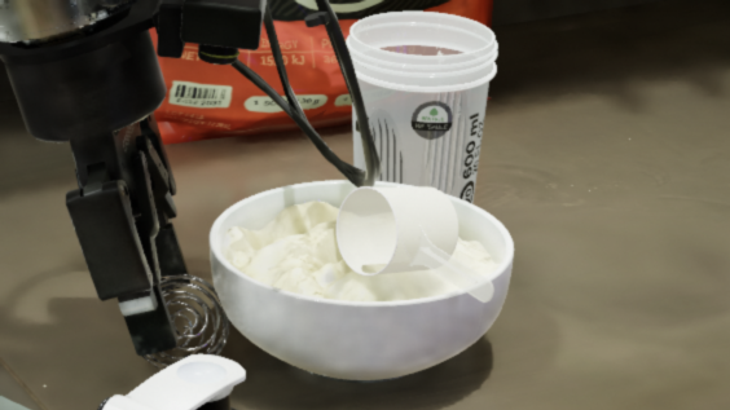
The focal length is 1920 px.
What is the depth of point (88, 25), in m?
0.924
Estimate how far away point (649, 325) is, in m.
1.120
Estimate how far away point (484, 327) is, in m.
1.020
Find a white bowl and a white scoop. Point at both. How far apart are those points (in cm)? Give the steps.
White bowl: at (341, 326), depth ≈ 97.6 cm
White scoop: at (416, 237), depth ≈ 99.3 cm
Difference in the image plane ≈ 6.0 cm
Depth difference = 99.3 - 97.6 = 1.7 cm
Distance = √(difference in the image plane² + depth difference²) = √(6.0² + 1.7²) = 6.2 cm
